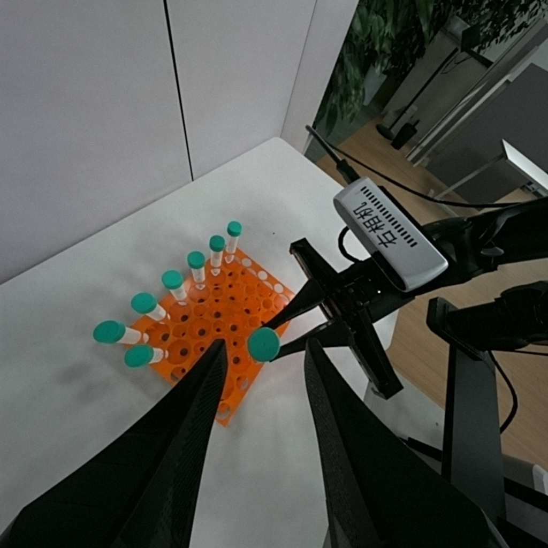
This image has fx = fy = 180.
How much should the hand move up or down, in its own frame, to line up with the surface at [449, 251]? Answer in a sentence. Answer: In the tool frame, the up-or-down offset from the tool line to the surface at [449, 251] is 31 mm up.
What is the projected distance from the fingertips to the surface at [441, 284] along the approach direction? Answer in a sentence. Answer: Projected onto the approach axis, the distance from the fingertips to the surface at [441, 284] comes to 30 mm.
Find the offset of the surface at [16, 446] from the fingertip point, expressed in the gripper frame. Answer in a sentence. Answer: The TCP reaches the surface at [16, 446] after a tool-frame translation of 280 mm left, 172 mm down and 29 mm forward.
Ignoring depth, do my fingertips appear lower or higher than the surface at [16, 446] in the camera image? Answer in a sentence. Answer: The fingertips are higher in the camera image.
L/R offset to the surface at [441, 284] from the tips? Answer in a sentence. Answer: I need to move sideways to line up with the surface at [441, 284], and the move is 117 mm right.
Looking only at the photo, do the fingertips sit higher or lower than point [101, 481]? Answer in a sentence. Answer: The fingertips are higher in the photo.
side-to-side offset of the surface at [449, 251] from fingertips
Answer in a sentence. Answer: The left-right offset of the surface at [449, 251] with respect to the end effector is 181 mm right.
